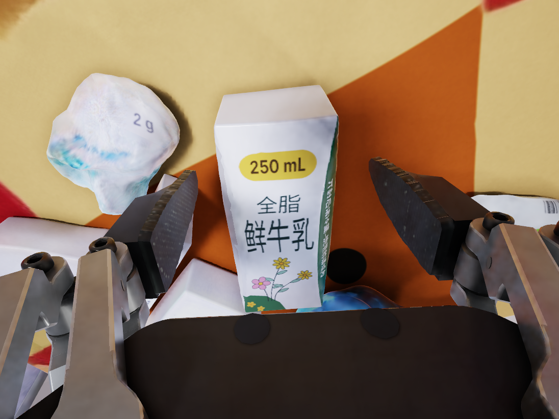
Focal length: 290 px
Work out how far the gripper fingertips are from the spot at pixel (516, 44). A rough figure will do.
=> 12 centimetres
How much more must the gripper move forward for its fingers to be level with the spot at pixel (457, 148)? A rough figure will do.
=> 3 centimetres
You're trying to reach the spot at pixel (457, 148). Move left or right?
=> right
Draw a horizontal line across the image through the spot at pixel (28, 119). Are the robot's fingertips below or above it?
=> below
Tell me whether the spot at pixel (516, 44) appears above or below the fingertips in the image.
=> above
